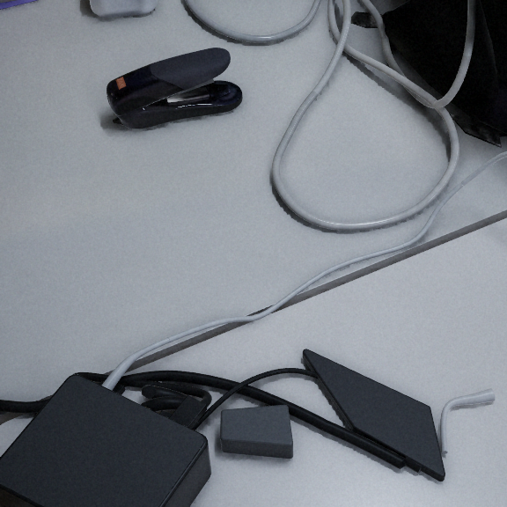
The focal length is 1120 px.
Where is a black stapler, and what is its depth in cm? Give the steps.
Position in the image: (170, 96)
Endpoints: (166, 59), (180, 119)
Apparent size = √((180 − 166)² + (119 − 59)²) = 62 px
Actual size ≈ 6.2 cm
Distance = focal length × actual size ÷ apparent size = 1120 × 6.2 ÷ 62 = 112.0 cm
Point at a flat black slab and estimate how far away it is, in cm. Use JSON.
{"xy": [386, 413], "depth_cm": 90.3}
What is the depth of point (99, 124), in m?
1.12
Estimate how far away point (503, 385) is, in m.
0.94
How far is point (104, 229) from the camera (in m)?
1.03
